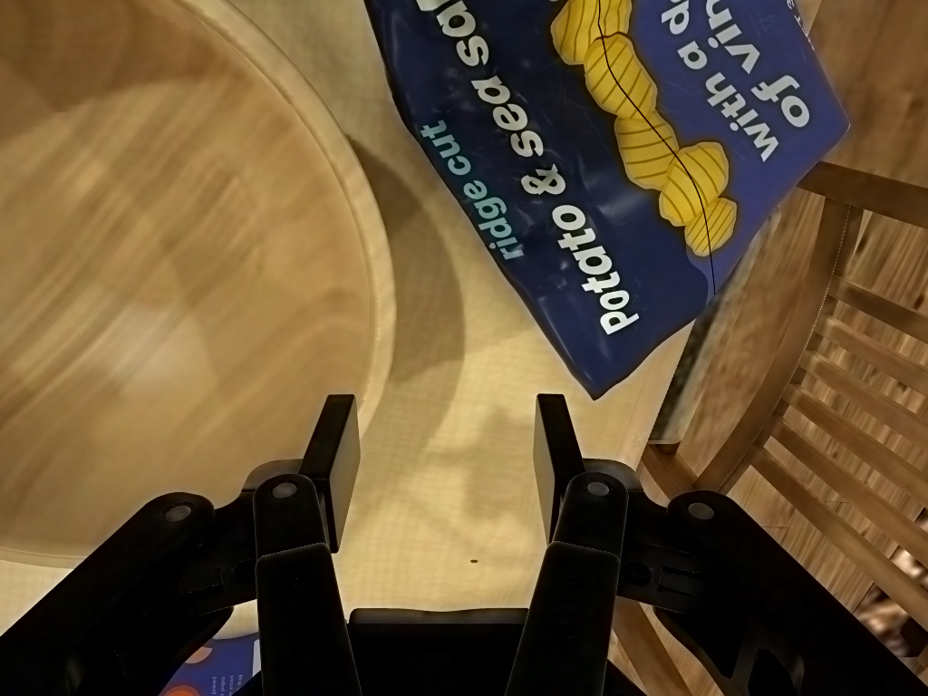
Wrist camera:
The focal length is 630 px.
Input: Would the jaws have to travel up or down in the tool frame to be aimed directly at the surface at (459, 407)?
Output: Down
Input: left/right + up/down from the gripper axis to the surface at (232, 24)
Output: Left 0.073 meters, up 0.098 meters
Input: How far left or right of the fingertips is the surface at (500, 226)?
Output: Right 0.021 meters
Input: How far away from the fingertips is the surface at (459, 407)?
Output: 0.269 meters
